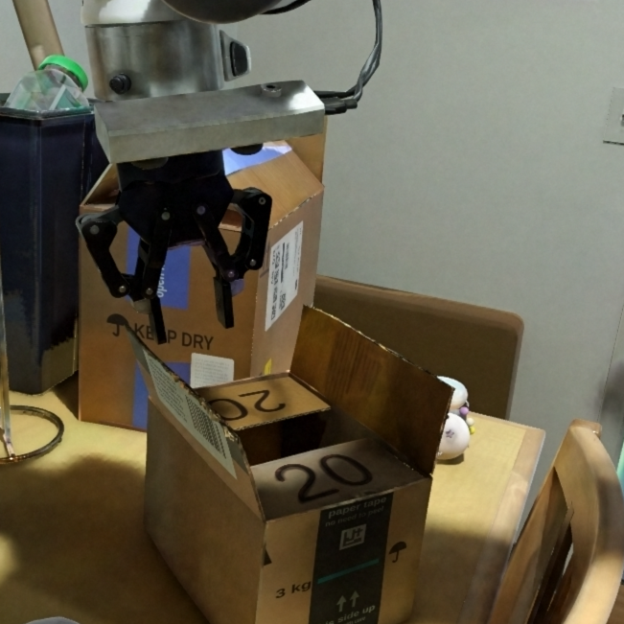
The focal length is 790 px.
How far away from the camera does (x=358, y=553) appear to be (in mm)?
617

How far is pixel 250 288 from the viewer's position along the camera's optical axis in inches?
34.39

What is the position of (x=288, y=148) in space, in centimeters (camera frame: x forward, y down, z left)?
(113.2, -23.3, 3.4)

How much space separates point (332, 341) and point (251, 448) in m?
0.151

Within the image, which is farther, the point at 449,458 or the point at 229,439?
the point at 449,458

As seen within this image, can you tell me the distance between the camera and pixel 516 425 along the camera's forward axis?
1075 millimetres

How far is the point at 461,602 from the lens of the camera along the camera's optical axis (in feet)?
2.341

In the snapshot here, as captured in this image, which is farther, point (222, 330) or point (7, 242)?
point (7, 242)

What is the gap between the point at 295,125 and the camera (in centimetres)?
49.0

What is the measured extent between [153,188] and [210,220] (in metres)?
0.046

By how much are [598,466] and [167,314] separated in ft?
1.594

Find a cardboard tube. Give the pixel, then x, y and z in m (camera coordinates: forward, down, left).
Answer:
(35, 40), at (1.049, -0.353, 0.359)

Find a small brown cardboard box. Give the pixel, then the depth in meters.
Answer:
[329,506], 0.585 meters

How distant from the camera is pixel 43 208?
943 mm

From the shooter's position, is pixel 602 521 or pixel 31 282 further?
pixel 31 282

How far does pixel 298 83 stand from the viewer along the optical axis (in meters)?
0.508

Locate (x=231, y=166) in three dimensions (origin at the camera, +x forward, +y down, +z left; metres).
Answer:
(0.909, -0.166, 0.091)

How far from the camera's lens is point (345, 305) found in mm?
1836

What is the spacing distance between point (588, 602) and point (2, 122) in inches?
30.37
